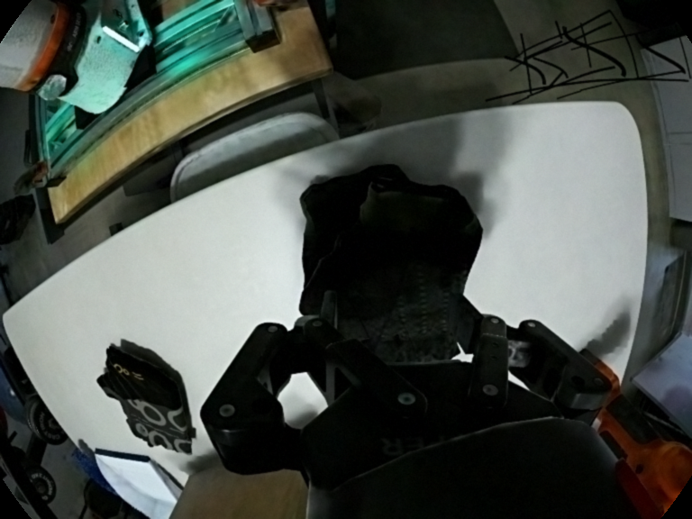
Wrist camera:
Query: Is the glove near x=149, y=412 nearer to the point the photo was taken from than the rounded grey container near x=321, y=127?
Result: Yes.
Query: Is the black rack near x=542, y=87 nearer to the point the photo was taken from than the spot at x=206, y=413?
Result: No.
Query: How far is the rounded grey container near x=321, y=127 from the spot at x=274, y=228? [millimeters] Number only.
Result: 302
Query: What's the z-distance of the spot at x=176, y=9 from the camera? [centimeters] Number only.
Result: 26.7
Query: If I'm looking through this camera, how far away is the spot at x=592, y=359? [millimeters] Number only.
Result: 239
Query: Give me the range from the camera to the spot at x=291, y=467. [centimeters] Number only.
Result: 6.4
